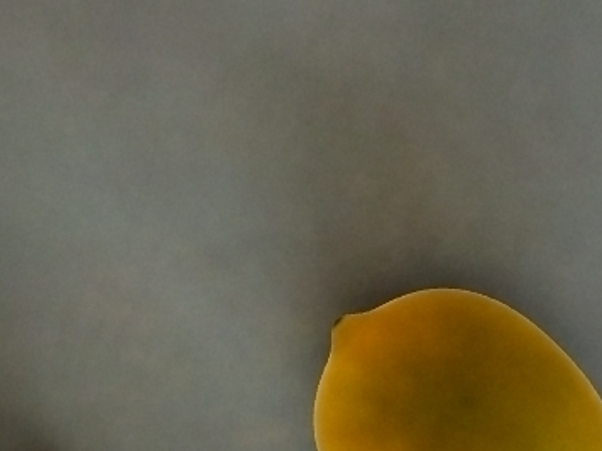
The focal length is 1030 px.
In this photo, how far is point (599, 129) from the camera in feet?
0.734

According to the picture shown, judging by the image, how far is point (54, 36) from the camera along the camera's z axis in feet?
0.723

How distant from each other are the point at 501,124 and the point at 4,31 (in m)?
0.110

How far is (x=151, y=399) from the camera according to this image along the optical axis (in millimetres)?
235

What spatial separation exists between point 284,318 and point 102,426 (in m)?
0.050

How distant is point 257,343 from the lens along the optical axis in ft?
0.762

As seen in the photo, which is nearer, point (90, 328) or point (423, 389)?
point (423, 389)

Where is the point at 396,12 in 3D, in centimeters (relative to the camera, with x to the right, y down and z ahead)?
(2.0, -4.5, 22.0)

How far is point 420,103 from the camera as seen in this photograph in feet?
0.731

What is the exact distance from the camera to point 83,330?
232 mm

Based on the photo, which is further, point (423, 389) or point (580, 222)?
point (580, 222)

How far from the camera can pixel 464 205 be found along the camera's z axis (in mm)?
227

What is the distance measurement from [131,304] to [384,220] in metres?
0.060

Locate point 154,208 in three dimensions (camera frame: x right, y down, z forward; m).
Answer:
(-0.033, -0.004, 0.227)

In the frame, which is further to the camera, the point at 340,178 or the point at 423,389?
the point at 340,178

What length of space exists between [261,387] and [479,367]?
0.212ft

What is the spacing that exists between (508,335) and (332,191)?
0.178ft

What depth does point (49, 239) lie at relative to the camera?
22.8cm

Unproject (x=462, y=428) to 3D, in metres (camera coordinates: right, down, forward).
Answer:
(0.028, 0.035, 0.182)

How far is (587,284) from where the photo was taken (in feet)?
0.754

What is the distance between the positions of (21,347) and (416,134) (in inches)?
4.00
